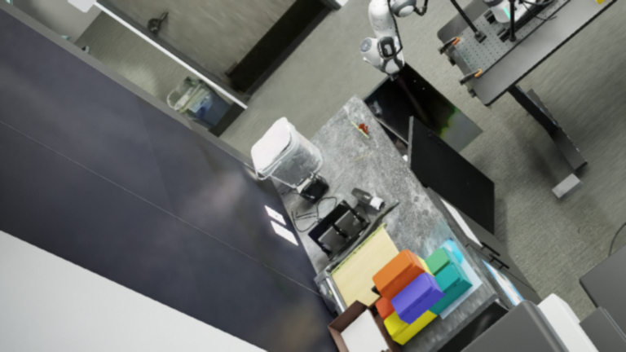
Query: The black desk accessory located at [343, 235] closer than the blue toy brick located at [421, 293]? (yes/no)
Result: No.
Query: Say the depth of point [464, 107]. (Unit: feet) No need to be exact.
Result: Looks like 16 feet.
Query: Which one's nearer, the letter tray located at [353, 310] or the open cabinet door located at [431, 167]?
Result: That would be the letter tray.
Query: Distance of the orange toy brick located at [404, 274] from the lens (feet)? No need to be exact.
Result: I'd say 11 feet.
